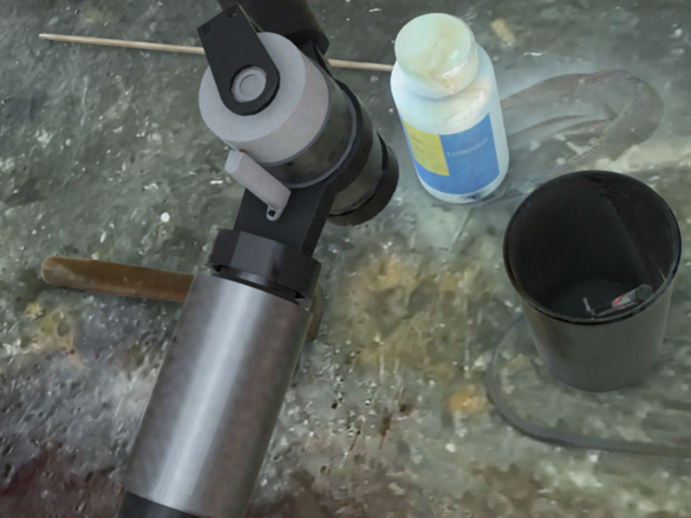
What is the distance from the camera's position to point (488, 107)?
78.1 centimetres

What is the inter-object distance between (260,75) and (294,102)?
0.025 meters

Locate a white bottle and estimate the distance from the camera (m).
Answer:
(458, 157), 0.807 m

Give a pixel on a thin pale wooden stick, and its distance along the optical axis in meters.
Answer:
(120,44), 1.014 meters

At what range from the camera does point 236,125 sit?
57.6 centimetres

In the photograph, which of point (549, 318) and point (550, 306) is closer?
point (549, 318)

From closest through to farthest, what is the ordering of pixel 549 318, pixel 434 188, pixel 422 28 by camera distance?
pixel 549 318
pixel 422 28
pixel 434 188

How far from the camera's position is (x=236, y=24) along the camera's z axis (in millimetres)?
590

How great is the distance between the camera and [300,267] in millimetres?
605

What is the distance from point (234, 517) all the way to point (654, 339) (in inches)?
11.51

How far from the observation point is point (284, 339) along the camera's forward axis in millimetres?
598

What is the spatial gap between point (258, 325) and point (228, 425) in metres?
0.052

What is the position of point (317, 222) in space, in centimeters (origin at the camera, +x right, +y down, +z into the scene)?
(-1.5, -1.9, 62.0)

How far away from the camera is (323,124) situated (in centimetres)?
58.9

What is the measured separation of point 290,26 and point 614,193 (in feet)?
0.727

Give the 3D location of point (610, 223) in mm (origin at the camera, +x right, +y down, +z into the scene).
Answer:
(169, -22, 746)

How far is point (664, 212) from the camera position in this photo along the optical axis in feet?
2.247

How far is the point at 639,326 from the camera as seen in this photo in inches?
26.77

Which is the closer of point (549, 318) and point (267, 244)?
point (267, 244)

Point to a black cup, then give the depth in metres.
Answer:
(629, 240), 0.751 metres
